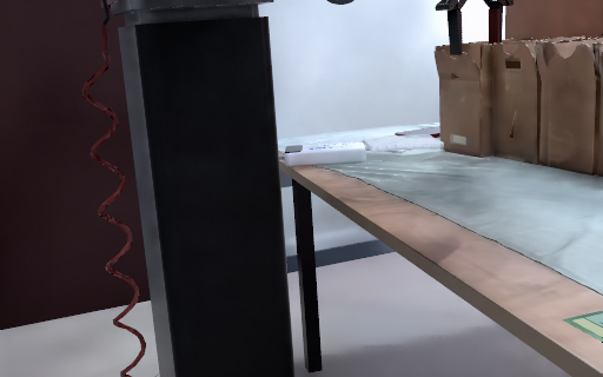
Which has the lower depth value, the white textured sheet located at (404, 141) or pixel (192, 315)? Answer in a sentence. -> That's pixel (192, 315).
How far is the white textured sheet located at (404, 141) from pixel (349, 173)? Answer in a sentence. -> It's about 0.16 meters.
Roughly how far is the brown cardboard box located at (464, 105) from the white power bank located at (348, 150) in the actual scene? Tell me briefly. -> approx 0.22 meters
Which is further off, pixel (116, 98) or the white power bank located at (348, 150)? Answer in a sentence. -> My answer is pixel (116, 98).
